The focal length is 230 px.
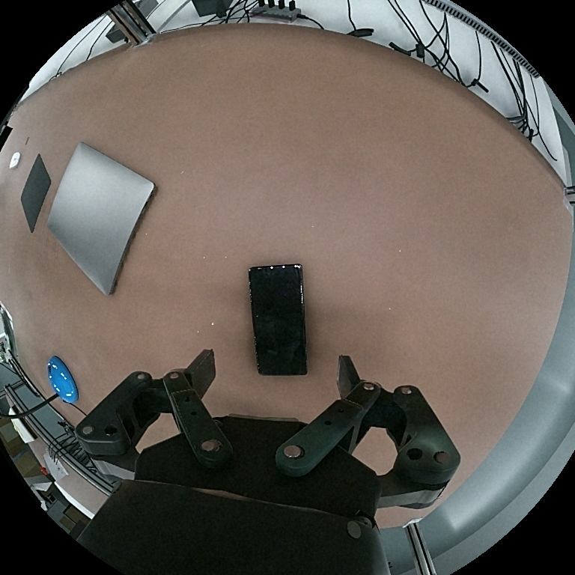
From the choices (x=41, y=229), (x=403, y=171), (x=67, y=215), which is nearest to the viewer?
(x=403, y=171)

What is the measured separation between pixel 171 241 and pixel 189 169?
0.113m

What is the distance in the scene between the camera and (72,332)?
35.0 cm

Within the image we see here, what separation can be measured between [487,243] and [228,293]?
435mm

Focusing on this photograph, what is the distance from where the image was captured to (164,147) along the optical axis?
28.6cm

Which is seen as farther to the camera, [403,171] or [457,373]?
[457,373]

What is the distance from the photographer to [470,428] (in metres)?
0.332

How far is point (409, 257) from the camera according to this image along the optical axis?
0.958 ft

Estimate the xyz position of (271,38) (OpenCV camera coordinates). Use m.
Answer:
(-0.030, -0.470, 0.242)

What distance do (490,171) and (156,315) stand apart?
0.639 m

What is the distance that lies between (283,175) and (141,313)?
314mm

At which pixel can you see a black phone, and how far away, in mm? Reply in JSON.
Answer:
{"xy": [275, 329], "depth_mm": 302}

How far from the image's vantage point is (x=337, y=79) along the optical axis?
10.02 inches

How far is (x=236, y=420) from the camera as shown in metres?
0.080

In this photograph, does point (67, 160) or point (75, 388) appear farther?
point (75, 388)

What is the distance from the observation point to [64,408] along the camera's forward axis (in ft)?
1.326

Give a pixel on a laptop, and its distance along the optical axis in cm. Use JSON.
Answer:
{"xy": [88, 220], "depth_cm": 29.4}

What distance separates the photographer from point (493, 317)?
0.295 meters

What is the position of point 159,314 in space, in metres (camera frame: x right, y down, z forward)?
(-0.207, 0.043, 0.325)
